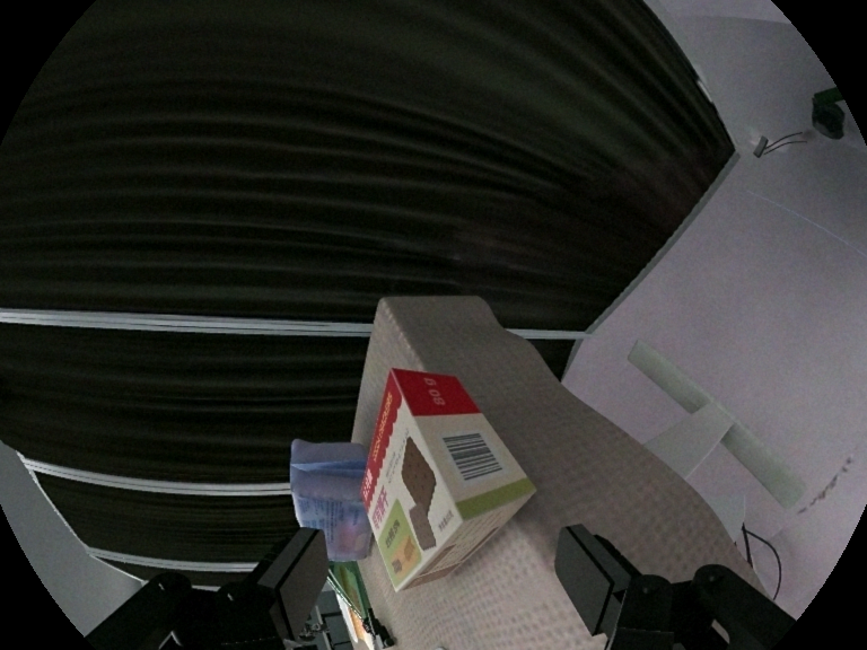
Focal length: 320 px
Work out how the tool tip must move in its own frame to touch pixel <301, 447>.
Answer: Left 170mm, down 51mm and forward 278mm
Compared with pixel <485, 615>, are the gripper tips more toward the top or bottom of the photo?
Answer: Top
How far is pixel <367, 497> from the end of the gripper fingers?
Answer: 165mm
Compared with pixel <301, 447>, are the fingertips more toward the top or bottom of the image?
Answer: Bottom
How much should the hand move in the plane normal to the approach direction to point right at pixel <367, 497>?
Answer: Left 57mm and down 49mm
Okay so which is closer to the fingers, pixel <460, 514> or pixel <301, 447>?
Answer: Pixel <460, 514>
